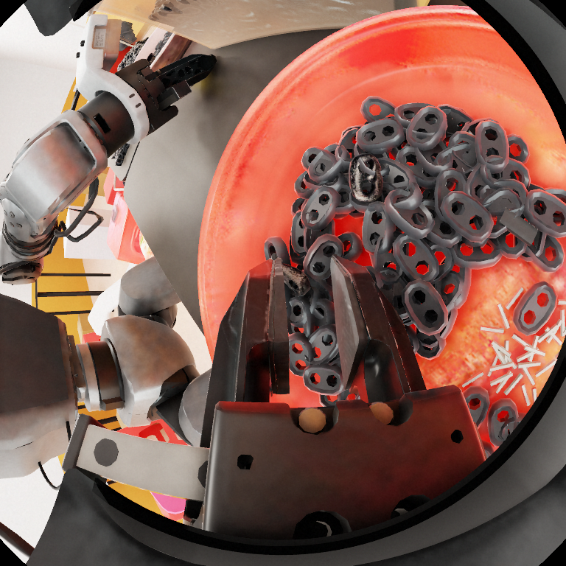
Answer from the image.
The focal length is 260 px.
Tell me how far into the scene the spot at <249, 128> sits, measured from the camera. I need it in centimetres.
Approximately 12.2 cm
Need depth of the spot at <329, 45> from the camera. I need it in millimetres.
Approximately 90 mm
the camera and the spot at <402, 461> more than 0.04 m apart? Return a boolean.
False
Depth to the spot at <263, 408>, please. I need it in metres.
Approximately 0.030 m
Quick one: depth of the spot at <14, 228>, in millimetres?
Approximately 135 mm
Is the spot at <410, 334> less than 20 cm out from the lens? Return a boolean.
True
